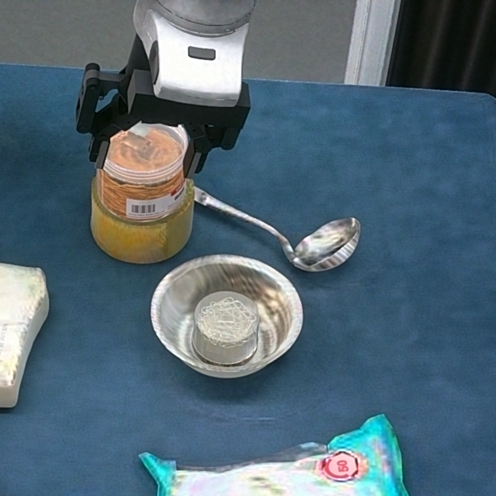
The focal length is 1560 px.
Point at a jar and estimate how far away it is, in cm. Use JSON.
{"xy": [168, 196], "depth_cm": 141.6}
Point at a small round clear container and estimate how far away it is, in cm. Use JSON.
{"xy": [228, 325], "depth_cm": 137.4}
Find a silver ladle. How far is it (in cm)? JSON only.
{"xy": [340, 242], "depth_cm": 148.6}
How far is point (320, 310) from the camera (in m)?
1.446
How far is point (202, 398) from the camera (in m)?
1.371
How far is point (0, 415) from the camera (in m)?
1.346
